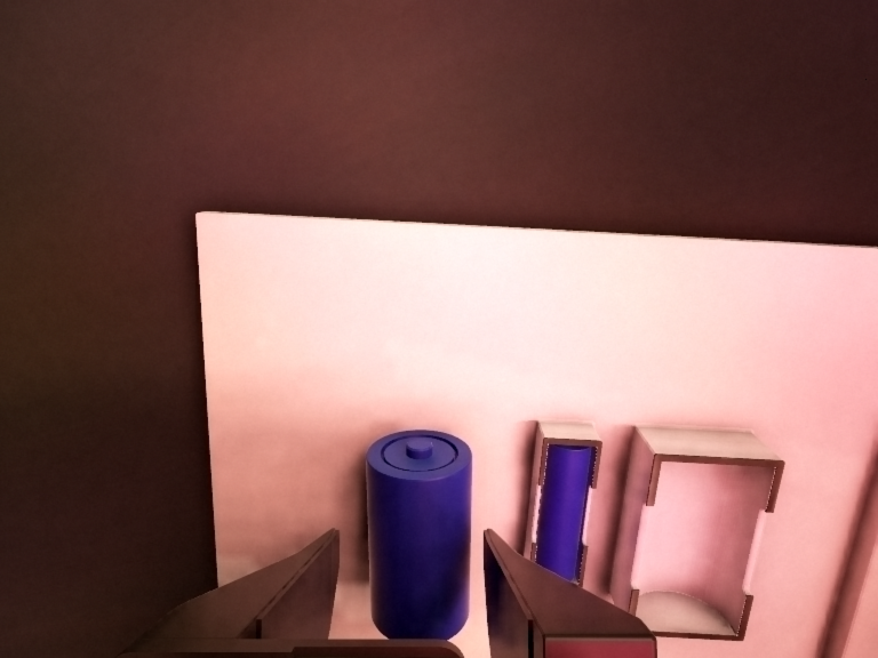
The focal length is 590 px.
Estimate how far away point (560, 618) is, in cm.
11.2
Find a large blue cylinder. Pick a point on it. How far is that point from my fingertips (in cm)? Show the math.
Where the fingertips would meet: pixel (411, 548), depth: about 18.2 cm
Large blue cylinder: pixel (412, 483), depth: about 16.6 cm
Forward = object depth - fingertip depth = 16.6 - 18.2 = -1.6 cm
Right of the fingertips: about 0.1 cm
Down from the fingertips: about -2.4 cm
Total distance = sqrt(forward^2 + right^2 + down^2) = sqrt((-1.6)^2 + 0.1^2 + (-2.4)^2) = 2.9 cm
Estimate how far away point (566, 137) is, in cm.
17.7
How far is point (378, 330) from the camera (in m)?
0.19
